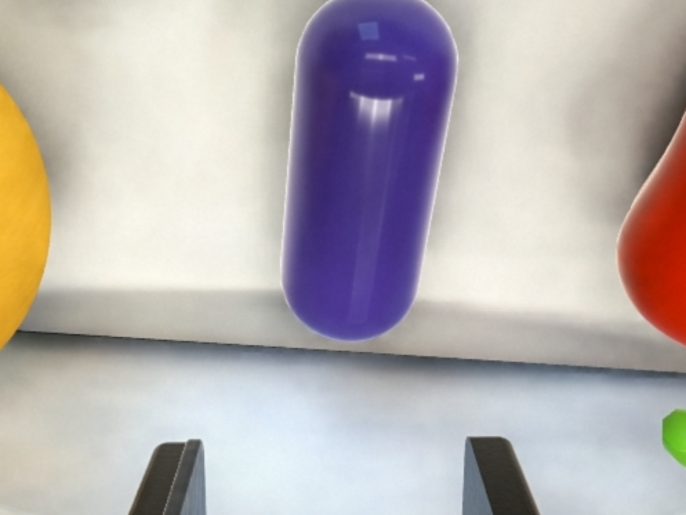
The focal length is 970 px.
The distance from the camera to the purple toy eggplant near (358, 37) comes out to 15 cm.
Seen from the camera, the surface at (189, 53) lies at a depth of 17 cm.
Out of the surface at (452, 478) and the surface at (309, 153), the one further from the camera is the surface at (452, 478).
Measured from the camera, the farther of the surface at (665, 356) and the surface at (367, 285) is the surface at (665, 356).
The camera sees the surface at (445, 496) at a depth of 19 cm.
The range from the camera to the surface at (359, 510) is 19 cm.
